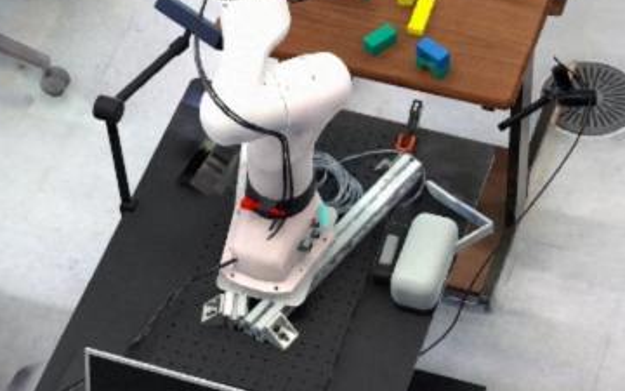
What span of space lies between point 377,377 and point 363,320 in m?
0.12

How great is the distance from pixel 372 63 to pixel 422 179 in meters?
0.28

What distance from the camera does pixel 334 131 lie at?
3.96m

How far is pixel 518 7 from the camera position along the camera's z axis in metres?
4.12

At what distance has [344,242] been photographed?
12.302ft

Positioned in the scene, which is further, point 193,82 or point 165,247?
point 193,82

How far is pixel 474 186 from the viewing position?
3882 millimetres

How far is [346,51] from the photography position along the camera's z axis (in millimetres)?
4068

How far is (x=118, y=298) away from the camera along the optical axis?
12.339ft

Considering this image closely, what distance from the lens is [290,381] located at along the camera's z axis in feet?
11.87

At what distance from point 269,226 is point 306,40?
0.57 metres

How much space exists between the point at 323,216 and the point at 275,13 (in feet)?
1.48

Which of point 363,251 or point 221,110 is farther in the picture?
point 363,251

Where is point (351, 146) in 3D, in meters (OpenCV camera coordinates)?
(0.072, -0.089, 3.938)

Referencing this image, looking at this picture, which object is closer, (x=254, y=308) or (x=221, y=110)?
(x=221, y=110)

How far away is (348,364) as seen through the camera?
365.1 centimetres

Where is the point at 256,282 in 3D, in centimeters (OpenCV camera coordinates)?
(-9.7, 14.9, 367.6)
